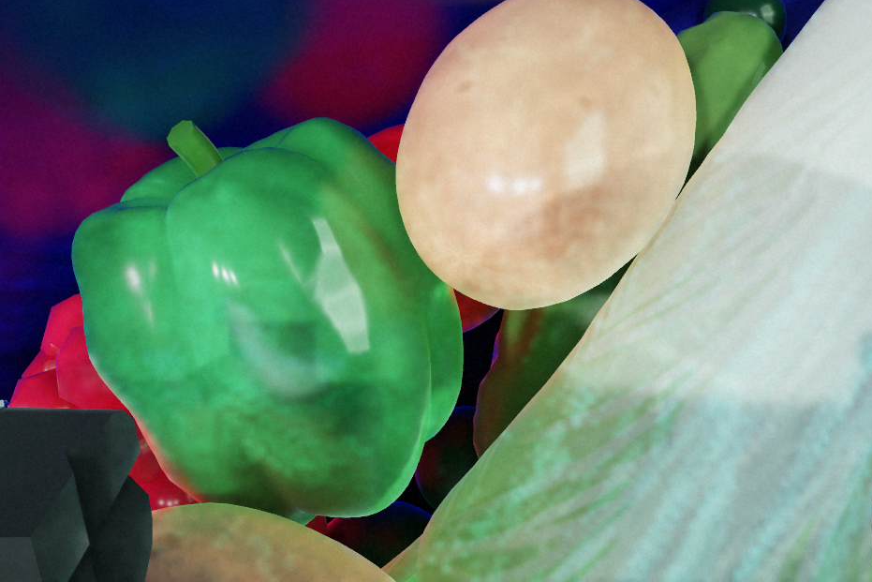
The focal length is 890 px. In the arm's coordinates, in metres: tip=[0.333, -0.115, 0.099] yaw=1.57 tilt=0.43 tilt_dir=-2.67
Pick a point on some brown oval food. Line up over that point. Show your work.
Brown oval food: pixel (576, 166)
Spot straight below the gripper: (600, 314)
Gap right in the picture ≈ -0.002 m
Gap up in the picture ≈ 0.029 m
Picture right, in the arm's axes = (cos(yaw), sin(yaw)) = (cos(1.57), sin(1.57)) = (0.001, 1.000)
Picture up, in the arm's axes = (-sin(yaw), cos(yaw)) = (-1.000, 0.001)
Move = gap right * picture right + gap up * picture up = -0.002 * (0.001, 1.000) + 0.029 * (-1.000, 0.001) = (-0.029, -0.002) m
New position = tip + move = (0.333, -0.115) + (-0.029, -0.002) = (0.304, -0.117) m
Distance to move = sqrt((-0.029)^2 + (-0.002)^2) = 0.029 m
Already lined up (within 0.02 m)? 0.029 >= 0.02, so no
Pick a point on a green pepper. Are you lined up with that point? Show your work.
Green pepper: pixel (245, 350)
Spot straight below the gripper: (600, 314)
Gap right in the picture ≈ -0.059 m
Gap up in the picture ≈ -0.002 m
Picture right, in the arm's axes = (cos(yaw), sin(yaw)) = (cos(1.57), sin(1.57)) = (0.001, 1.000)
Picture up, in the arm's axes = (-sin(yaw), cos(yaw)) = (-1.000, 0.001)
Move = gap right * picture right + gap up * picture up = -0.059 * (0.001, 1.000) + (-0.002) * (-1.000, 0.001) = (0.002, -0.059) m
New position = tip + move = (0.333, -0.115) + (0.002, -0.059) = (0.335, -0.174) m
Distance to move = sqrt(0.002^2 + (-0.059)^2) = 0.059 m
Lined up (within 0.02 m)? 0.059 >= 0.02, so no
